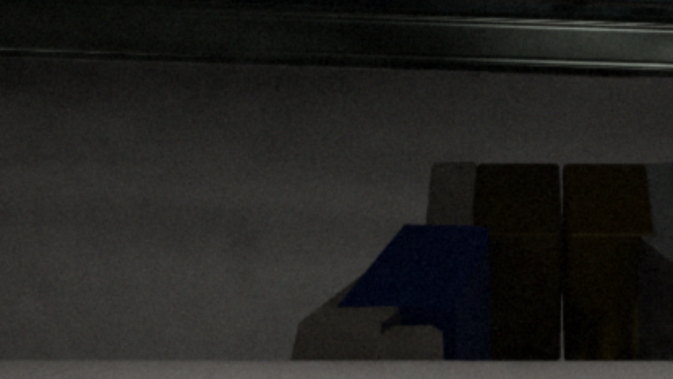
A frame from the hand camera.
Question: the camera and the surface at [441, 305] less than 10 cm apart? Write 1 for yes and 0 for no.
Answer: 0

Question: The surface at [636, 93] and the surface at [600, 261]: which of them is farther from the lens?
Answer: The surface at [636, 93]

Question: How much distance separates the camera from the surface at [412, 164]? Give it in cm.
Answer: About 37.9 cm

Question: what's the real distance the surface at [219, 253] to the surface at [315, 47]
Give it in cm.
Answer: About 22.5 cm

